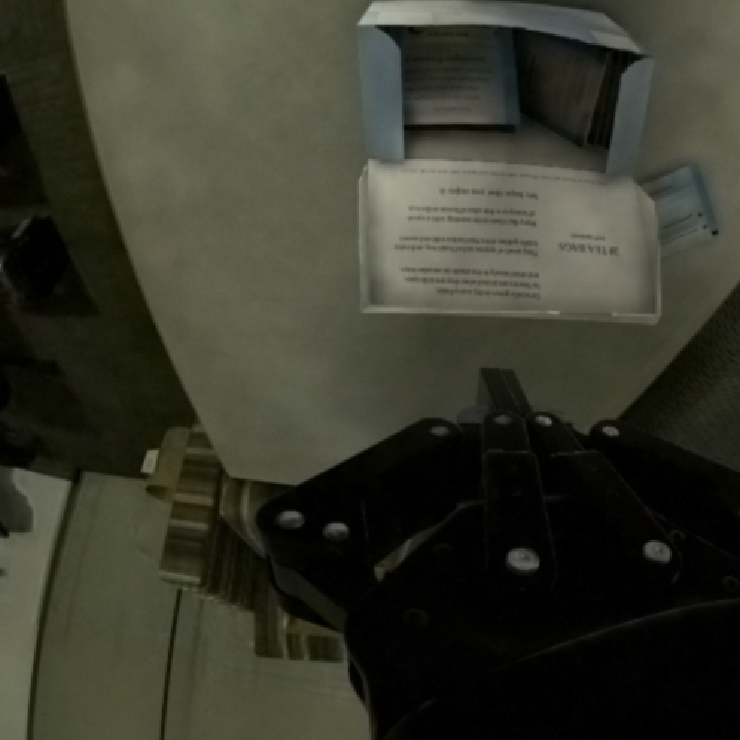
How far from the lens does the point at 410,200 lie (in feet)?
0.672

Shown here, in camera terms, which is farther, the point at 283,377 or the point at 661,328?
the point at 283,377

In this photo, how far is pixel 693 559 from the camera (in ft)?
0.236

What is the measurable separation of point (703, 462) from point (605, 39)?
0.170m

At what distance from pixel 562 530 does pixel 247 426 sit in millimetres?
578

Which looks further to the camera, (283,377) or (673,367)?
(673,367)

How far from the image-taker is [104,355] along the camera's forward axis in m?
1.350

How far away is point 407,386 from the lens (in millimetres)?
512

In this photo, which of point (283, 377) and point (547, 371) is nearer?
point (547, 371)

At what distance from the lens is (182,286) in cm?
40.4

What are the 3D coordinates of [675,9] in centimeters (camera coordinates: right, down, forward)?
(16.8, -20.7, 16.9)

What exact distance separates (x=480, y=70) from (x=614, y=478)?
0.669ft

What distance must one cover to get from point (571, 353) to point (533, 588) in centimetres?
41.9

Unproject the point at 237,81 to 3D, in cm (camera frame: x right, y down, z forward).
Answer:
(-8.6, -17.7, 24.5)

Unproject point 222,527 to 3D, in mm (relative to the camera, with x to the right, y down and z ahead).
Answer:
(-407, 428, 1192)

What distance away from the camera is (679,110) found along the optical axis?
0.222 m

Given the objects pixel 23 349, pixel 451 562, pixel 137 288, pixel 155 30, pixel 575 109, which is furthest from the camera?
pixel 23 349

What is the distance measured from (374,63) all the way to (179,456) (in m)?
1.680

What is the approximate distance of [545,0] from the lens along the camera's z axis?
18.6 cm

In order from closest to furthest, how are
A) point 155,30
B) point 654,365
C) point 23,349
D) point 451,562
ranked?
point 451,562
point 155,30
point 654,365
point 23,349

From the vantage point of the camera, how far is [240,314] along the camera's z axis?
0.432m

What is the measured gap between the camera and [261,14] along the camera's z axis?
209 millimetres

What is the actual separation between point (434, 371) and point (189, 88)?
35.0 centimetres
